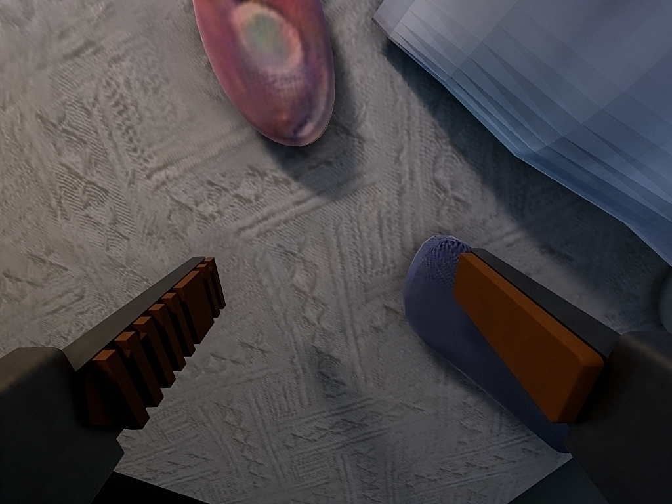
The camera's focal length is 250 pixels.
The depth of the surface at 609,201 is 3 inches.
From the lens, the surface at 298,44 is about 3 inches away.
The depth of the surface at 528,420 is 5 inches.
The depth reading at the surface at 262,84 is 3 inches.
